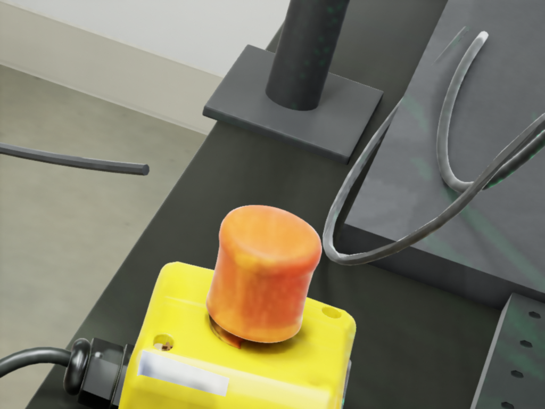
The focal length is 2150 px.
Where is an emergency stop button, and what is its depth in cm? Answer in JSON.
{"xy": [256, 299], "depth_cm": 75.9}
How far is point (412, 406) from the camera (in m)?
0.872
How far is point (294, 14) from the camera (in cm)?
103.6
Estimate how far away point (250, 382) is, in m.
0.762
